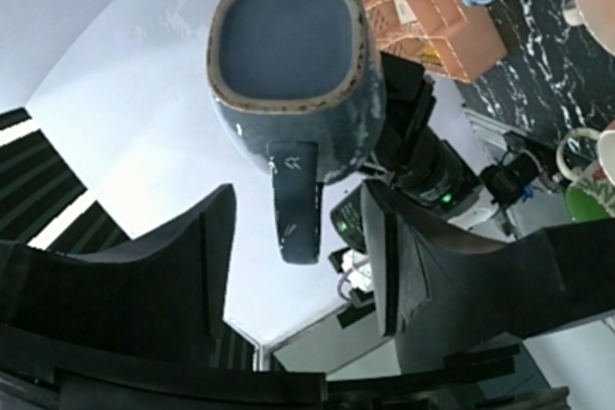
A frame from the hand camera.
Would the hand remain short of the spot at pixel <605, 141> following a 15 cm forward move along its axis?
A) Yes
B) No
B)
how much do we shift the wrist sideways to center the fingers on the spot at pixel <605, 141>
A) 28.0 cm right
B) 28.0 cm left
A)
